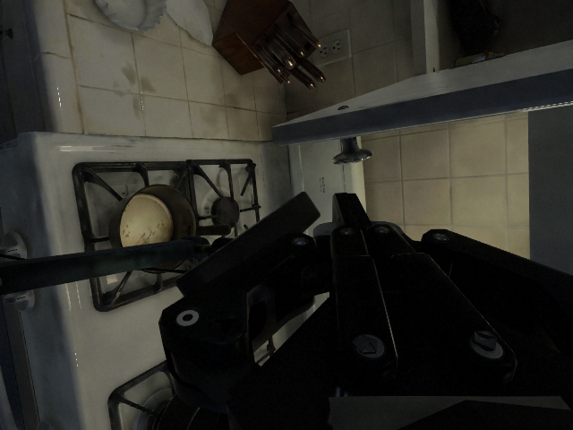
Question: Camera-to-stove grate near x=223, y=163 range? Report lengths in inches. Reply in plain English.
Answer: The depth of the stove grate near x=223, y=163 is 32.6 inches.

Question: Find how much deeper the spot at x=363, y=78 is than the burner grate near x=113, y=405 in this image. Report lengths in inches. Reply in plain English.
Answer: Relative to the burner grate near x=113, y=405, the spot at x=363, y=78 is further back by 10.4 inches.

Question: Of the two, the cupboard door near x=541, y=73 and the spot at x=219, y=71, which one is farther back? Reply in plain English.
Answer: Checking the cupboard door near x=541, y=73 against the spot at x=219, y=71, the farther from the camera turns out to be the spot at x=219, y=71.

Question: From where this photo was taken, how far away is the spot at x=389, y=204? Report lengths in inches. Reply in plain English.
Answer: Seen from the camera, the spot at x=389, y=204 lies at a depth of 34.6 inches.

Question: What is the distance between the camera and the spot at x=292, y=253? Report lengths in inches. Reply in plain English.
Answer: The depth of the spot at x=292, y=253 is 4.4 inches.

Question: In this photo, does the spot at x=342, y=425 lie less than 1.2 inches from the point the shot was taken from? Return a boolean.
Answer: false

